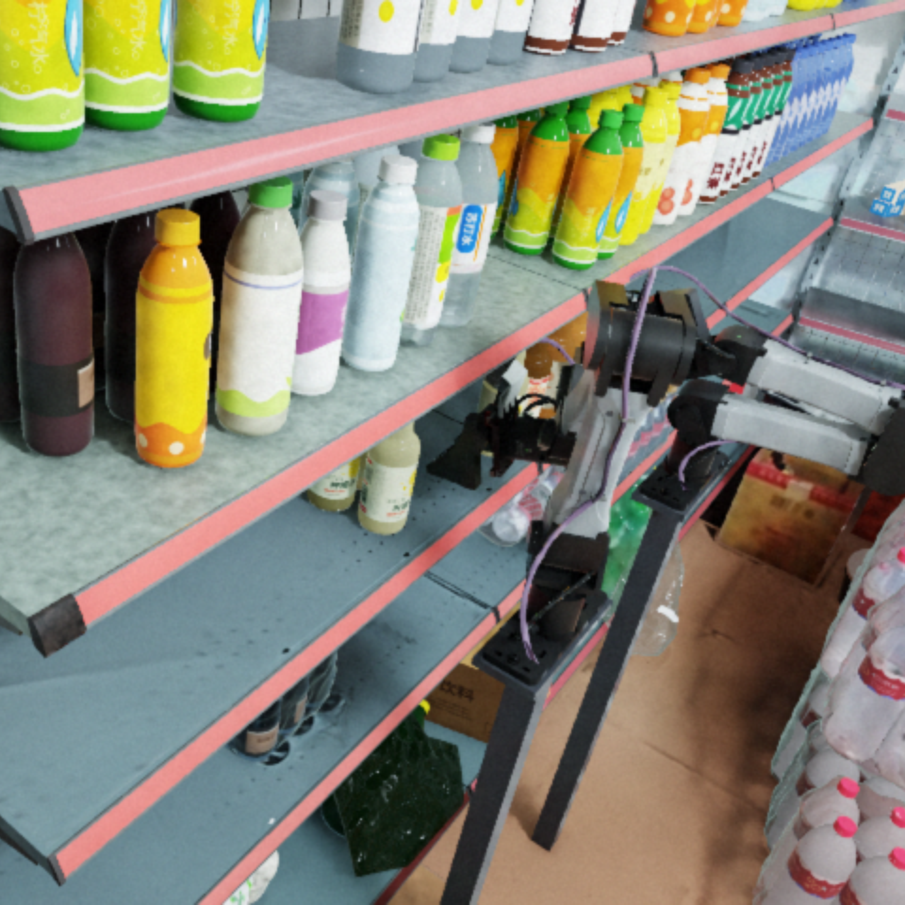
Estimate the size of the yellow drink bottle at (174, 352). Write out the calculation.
Actual span ≈ 22.0 cm
Opposite edges: (174, 209), (174, 467)
Apparent span = 467 − 209 = 258 px
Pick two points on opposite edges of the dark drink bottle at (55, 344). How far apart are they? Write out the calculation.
Actual span ≈ 5.9 cm
Opposite edges: (17, 347), (92, 343)
Apparent span = √((92 − 17)² + (347 − 343)²) = 75 px
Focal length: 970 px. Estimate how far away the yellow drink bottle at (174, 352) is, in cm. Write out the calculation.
Depth = focal length × actual span ÷ apparent span = 970 × 22.0 ÷ 258 = 82.7 cm
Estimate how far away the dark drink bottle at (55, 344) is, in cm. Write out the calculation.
Depth = focal length × actual span ÷ apparent span = 970 × 5.9 ÷ 75 = 76.3 cm
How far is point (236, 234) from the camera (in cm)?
81.7
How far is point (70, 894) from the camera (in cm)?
112.1
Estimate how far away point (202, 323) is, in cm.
77.9
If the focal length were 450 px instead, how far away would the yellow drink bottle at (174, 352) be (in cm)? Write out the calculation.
Depth = focal length × actual span ÷ apparent span = 450 × 22.0 ÷ 258 = 38.4 cm
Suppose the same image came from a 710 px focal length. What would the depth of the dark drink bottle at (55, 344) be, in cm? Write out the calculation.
Depth = focal length × actual span ÷ apparent span = 710 × 5.9 ÷ 75 = 55.9 cm
